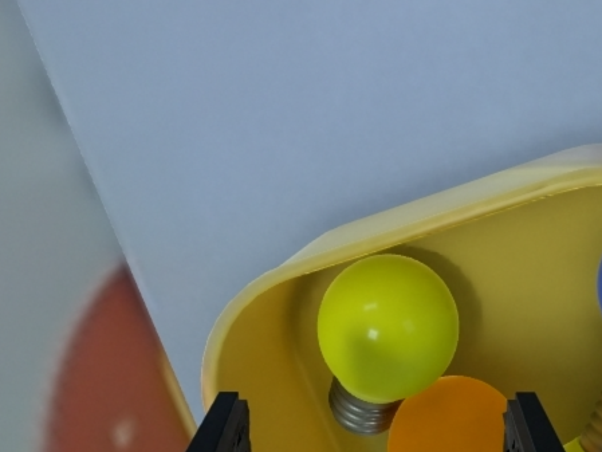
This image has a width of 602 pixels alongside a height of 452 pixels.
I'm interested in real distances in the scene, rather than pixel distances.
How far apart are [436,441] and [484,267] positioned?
55mm

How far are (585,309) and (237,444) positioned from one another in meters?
0.13

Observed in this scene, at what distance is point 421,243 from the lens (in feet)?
0.74

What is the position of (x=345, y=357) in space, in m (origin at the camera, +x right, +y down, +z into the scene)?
(0.013, 0.037, 0.201)

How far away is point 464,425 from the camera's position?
20.3cm

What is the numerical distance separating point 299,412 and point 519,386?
0.08 metres

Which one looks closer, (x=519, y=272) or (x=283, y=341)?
(x=519, y=272)

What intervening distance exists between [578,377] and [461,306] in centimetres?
4.4

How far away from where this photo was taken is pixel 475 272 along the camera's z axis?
223 millimetres

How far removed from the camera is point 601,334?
0.21 metres

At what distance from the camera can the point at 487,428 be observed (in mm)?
202

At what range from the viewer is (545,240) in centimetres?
21.1

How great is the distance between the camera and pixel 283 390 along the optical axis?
0.811 feet

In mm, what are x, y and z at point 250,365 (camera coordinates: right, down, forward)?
(-16, 44, 232)

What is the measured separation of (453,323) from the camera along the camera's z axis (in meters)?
0.20

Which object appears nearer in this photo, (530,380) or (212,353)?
(212,353)

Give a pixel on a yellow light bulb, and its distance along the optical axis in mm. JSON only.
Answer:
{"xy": [369, 348], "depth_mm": 196}

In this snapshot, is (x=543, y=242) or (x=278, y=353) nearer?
(x=543, y=242)
